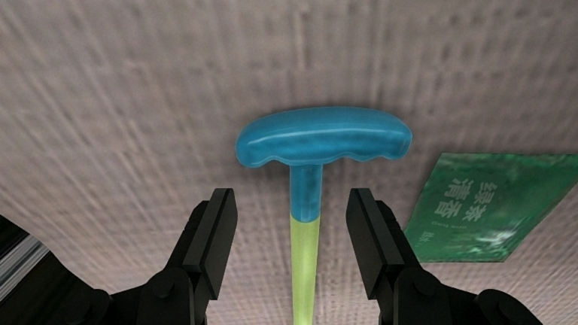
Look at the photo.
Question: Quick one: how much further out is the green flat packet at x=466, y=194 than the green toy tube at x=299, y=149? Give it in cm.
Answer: 3.6 centimetres

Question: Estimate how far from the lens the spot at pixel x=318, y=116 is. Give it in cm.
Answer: 9.3 centimetres

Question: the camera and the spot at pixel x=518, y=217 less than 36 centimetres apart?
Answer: Yep

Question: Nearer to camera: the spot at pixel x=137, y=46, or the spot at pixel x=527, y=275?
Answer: The spot at pixel x=137, y=46

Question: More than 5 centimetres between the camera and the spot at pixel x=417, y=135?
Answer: Yep

